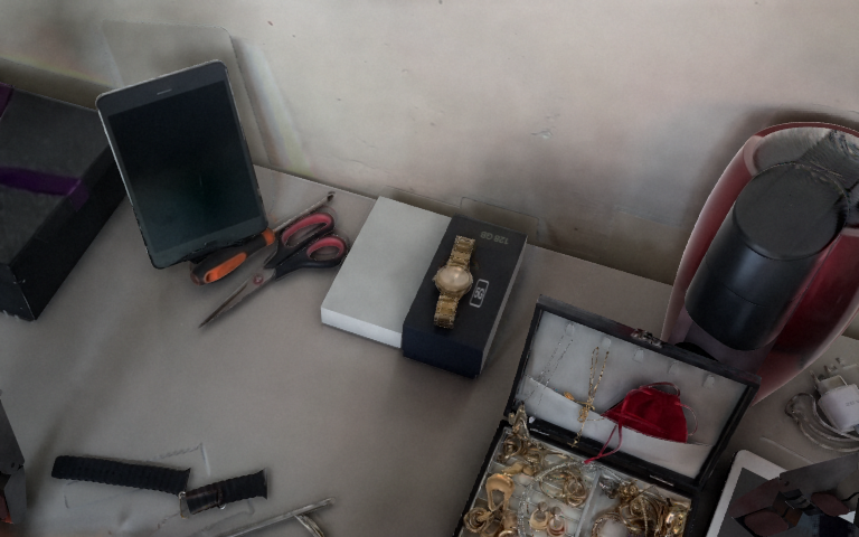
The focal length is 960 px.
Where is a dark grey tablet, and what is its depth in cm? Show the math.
Position in the image: (197, 135)
Edge pixels: (124, 184), (246, 143)
Size in the image = sqrt((246 - 124)^2 + (184 - 143)^2) = 129 px
Actual size ≈ 13.6 cm
Distance from the camera = focal length * actual size / size in the image = 960 * 13.6 / 129 = 101.2 cm
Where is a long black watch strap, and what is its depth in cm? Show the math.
Position in the image: (81, 464)
Edge pixels: (52, 468), (187, 482)
Size in the image = sqrt((187 - 52)^2 + (482 - 468)^2) = 136 px
Actual size ≈ 13.3 cm
Distance from the camera = focal length * actual size / size in the image = 960 * 13.3 / 136 = 93.9 cm
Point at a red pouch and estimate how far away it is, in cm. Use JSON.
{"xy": [632, 411], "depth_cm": 90.7}
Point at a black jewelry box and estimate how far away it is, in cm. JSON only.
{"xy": [711, 382], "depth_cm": 86.1}
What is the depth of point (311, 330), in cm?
105.6
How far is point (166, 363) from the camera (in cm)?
102.1
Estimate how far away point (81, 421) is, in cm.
97.5
